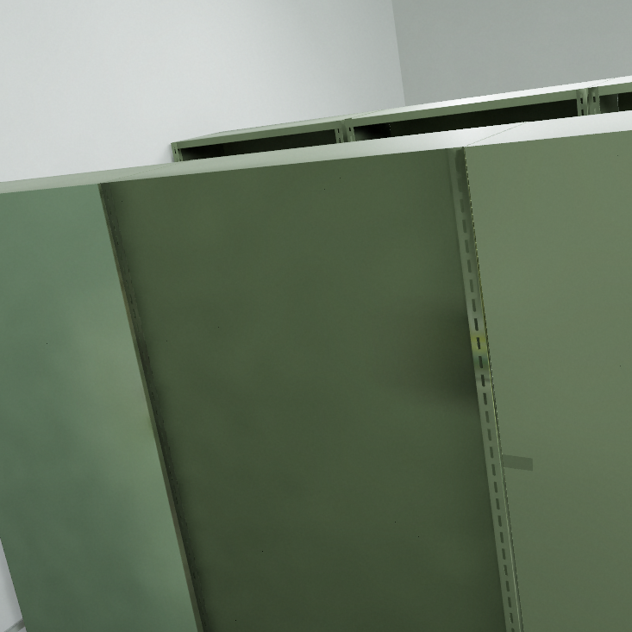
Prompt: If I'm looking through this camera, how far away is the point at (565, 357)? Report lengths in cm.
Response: The camera is 161 cm from the point at (565, 357).

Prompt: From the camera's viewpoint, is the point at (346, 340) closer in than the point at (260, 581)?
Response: Yes.

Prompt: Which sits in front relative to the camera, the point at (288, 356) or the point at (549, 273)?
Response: Looks like the point at (549, 273).

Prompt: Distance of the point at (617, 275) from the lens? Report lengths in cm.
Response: 150 cm.

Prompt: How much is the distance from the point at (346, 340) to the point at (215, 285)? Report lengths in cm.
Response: That's roughly 39 cm.

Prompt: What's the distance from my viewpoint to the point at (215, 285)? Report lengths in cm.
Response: Close to 207 cm.

